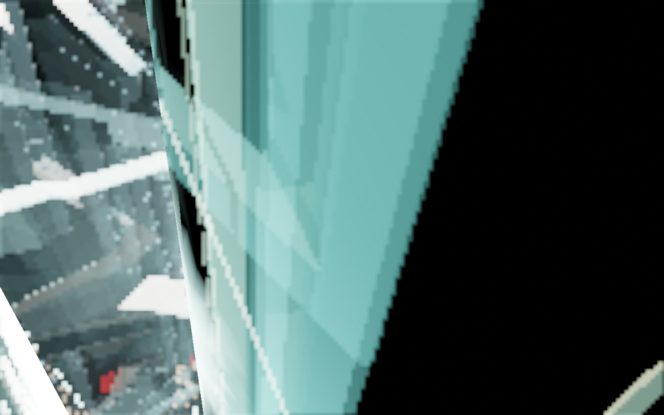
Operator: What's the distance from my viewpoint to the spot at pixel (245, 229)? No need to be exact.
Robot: 0.16 m
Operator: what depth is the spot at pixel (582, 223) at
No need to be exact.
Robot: 0.07 m
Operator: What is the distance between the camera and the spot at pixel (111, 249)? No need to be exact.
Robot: 0.20 m
